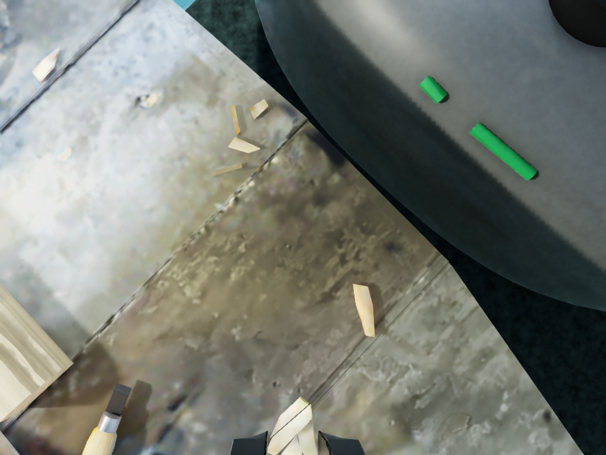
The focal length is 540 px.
Depth estimate for the wood chip near 48,60, please. In centimetres, please. Answer: 25.9 cm
Find the difference in distance from the camera, the point at 206,27 versus the point at 379,76. In centimetres, please. Answer: 21.6 cm
For this image, determine the depth of the chisel near 112,416. In centimetres, please. Answer: 24.3 cm
Now determine: the point at 509,59 or the point at 522,297, which is farther from the camera? Answer: The point at 522,297
Which is farther out, the point at 557,407 or the point at 473,250? Answer: The point at 557,407
How far into the scene is the point at 576,263, counting from the camera, in centimetres? Answer: 32.9 cm
